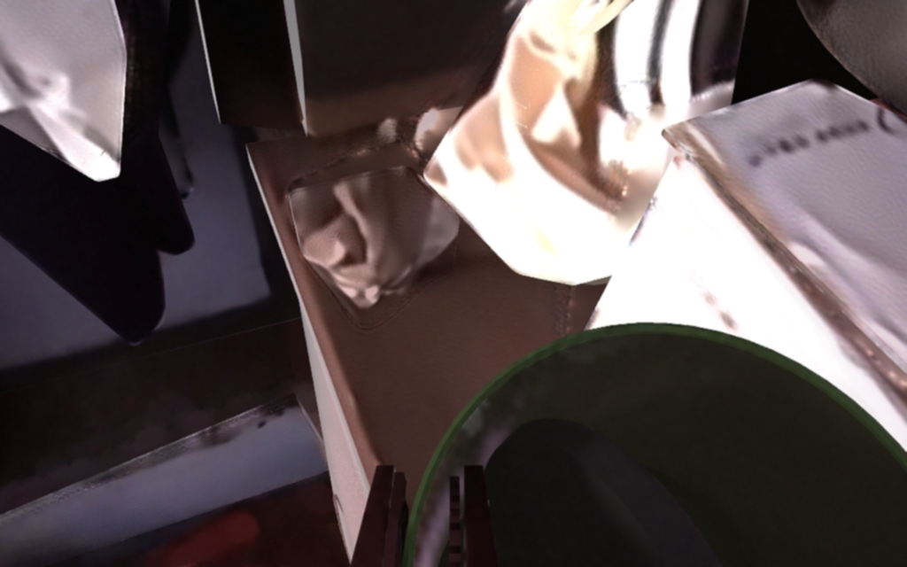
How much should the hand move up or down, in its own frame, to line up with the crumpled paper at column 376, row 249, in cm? It's 1.3 cm down in the gripper's frame.
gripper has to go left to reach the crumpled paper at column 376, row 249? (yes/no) yes
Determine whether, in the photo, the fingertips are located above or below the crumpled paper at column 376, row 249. In the photo, the fingertips are below the crumpled paper at column 376, row 249.
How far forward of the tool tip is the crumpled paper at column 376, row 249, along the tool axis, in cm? Roughly 21.0 cm ahead of the tips.
